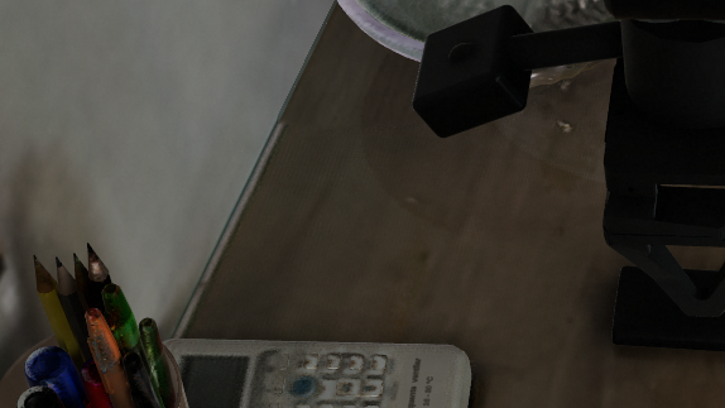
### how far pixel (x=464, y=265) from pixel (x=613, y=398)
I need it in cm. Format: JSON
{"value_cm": 10.2}

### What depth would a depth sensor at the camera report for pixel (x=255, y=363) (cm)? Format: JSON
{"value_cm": 91.3}

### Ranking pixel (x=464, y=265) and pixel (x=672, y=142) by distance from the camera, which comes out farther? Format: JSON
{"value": "pixel (x=464, y=265)"}

